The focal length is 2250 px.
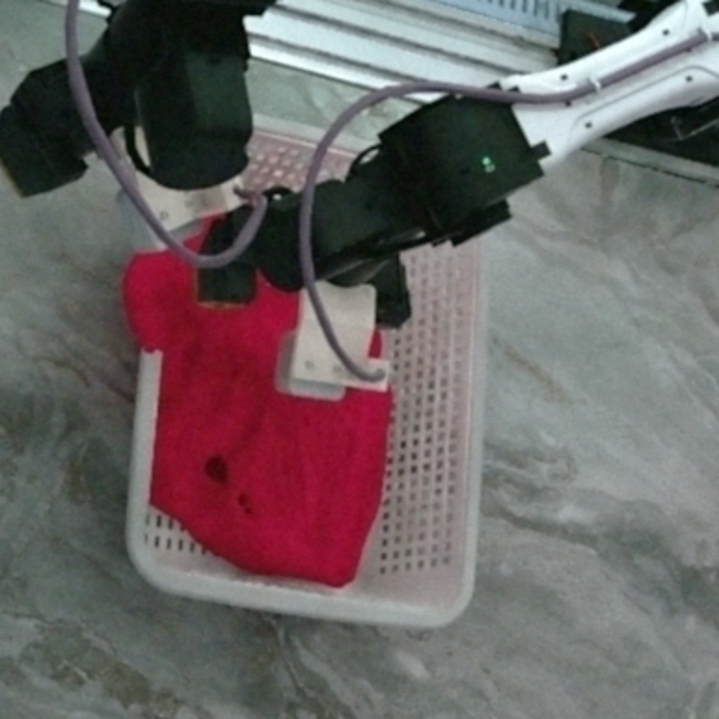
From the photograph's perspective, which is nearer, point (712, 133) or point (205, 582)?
point (205, 582)

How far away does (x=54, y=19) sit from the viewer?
1677mm

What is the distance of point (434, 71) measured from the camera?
1.826 metres

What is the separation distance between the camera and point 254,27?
175.6cm

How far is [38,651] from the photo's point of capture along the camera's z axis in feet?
5.123

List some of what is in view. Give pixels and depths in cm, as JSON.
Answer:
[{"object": "white plastic basket", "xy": [416, 608], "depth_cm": 160.1}]

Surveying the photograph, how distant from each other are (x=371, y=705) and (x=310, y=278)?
17.99 inches

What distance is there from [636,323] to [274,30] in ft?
1.263

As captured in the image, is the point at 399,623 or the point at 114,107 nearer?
the point at 114,107

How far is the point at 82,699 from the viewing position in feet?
5.146

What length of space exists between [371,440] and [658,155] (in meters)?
0.441

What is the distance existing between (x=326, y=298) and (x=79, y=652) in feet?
1.034

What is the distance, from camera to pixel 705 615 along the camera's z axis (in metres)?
1.825

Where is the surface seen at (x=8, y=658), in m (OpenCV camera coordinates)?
(-0.240, 0.205, 1.551)

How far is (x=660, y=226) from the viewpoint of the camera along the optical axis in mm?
1894

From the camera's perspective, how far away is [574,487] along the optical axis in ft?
5.890

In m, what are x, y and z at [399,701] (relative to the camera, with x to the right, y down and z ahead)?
(0.030, 0.255, 1.680)
